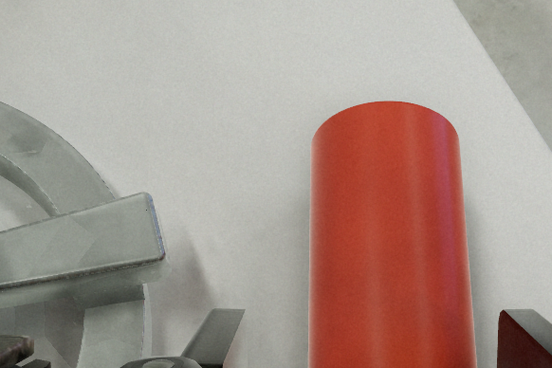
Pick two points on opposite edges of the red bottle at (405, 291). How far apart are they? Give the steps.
Real size ≈ 3.3 cm
Edge pixels: (309, 291), (471, 291)
Size in pixels = 471 - 309 = 162 px
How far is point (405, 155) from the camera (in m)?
0.174
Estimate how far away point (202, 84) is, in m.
0.222
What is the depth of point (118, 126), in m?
0.213
